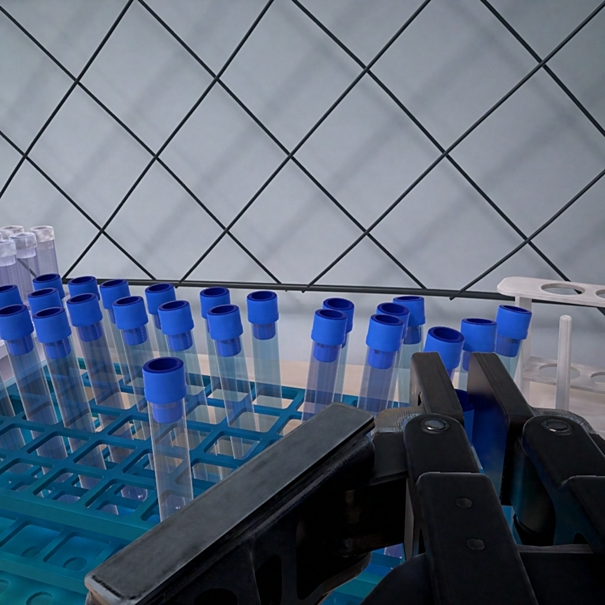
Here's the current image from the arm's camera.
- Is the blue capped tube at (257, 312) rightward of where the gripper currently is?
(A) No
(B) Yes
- (A) No
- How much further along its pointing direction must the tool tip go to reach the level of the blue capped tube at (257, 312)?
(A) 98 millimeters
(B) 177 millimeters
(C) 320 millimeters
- (A) 98 millimeters
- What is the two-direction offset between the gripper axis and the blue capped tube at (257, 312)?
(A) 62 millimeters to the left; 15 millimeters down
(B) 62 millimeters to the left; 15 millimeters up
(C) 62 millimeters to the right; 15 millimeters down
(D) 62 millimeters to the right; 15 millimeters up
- (A) 62 millimeters to the left; 15 millimeters down
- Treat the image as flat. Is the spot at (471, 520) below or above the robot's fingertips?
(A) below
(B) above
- (A) below
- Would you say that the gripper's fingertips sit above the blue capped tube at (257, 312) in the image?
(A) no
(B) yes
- (A) no
